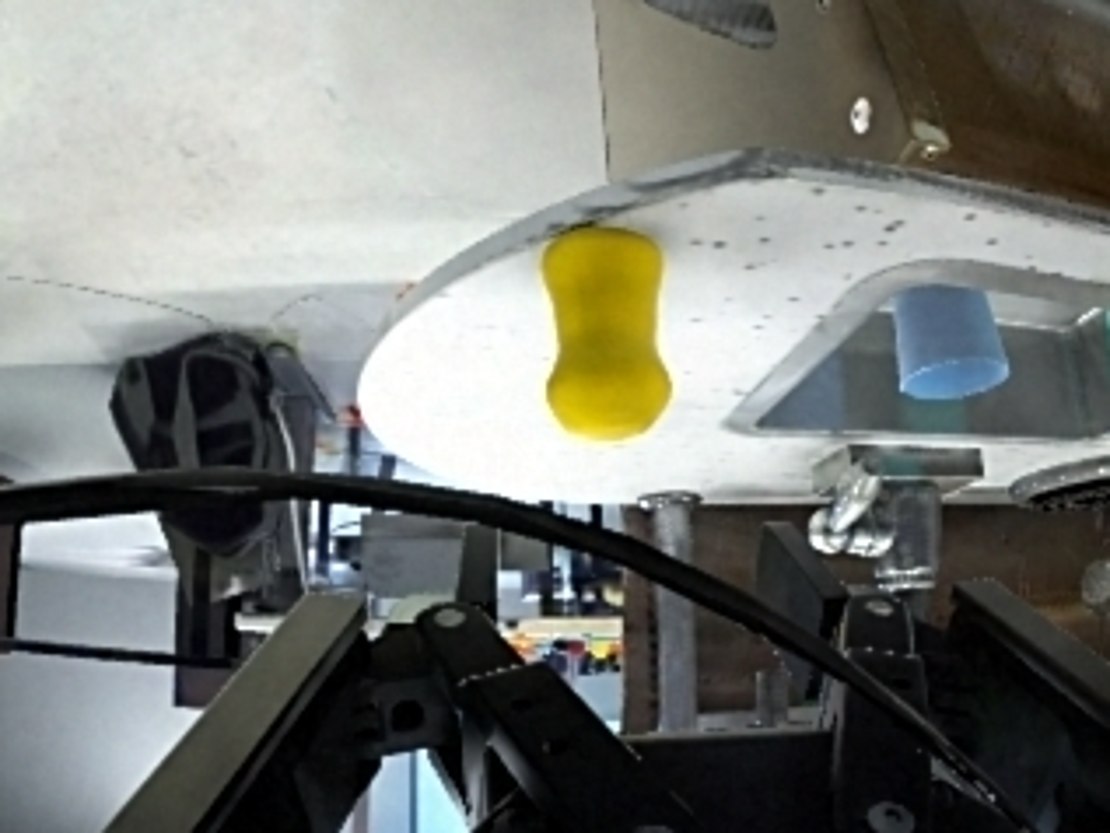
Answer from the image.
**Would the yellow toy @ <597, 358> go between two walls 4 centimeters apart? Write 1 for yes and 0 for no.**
1

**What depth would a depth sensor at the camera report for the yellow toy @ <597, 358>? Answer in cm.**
Depth: 18.0 centimeters.

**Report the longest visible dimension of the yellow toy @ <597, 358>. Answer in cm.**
Probably 5.3 centimeters.

